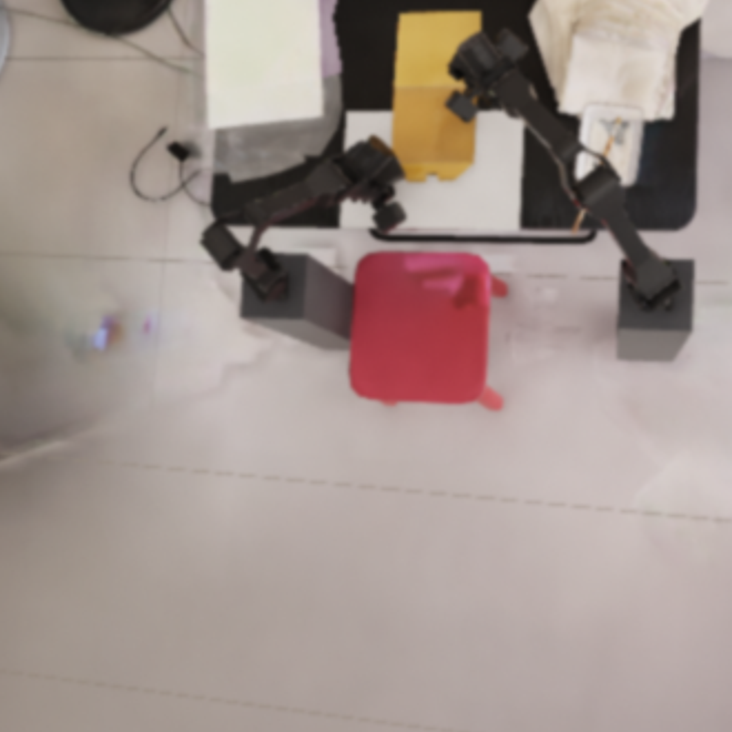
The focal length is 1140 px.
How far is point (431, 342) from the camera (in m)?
2.62
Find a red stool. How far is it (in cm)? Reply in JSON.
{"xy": [446, 322], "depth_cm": 261.3}
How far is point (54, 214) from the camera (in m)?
3.35
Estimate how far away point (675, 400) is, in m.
2.90
